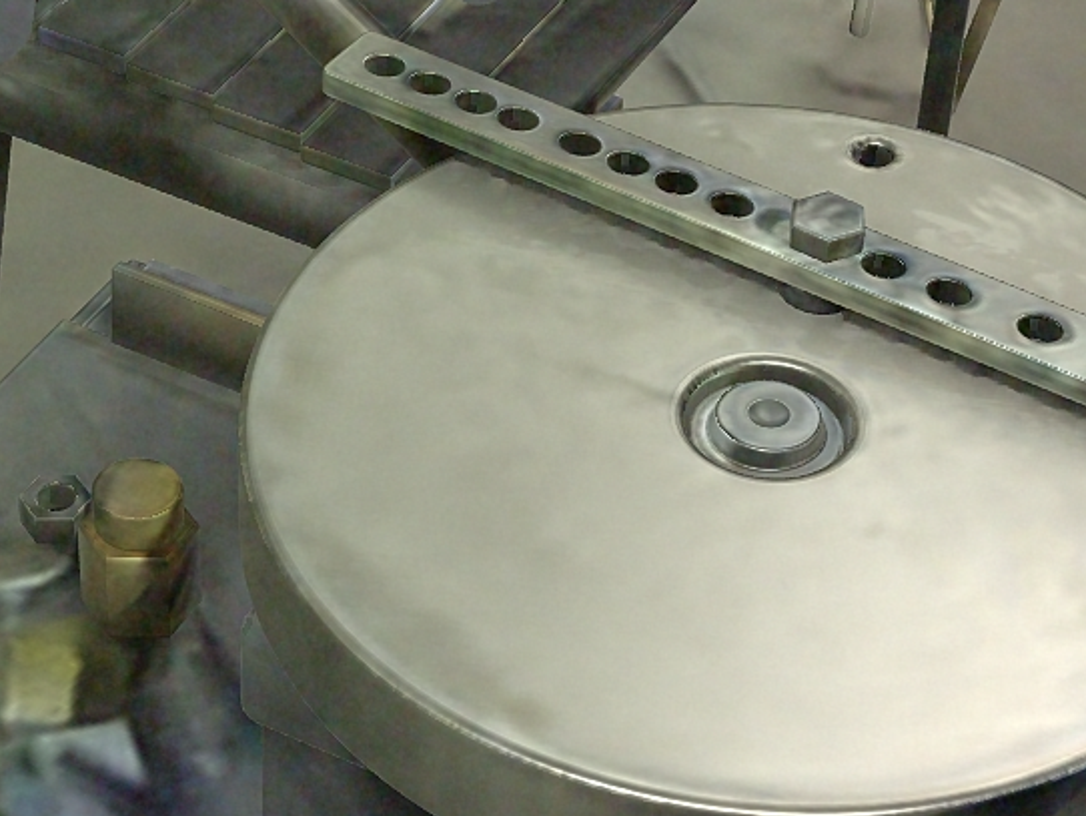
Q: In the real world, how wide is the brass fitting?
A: 2.8 cm
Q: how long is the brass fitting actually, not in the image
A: 4.2 cm
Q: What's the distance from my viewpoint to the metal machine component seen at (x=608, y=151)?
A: 67.3 cm
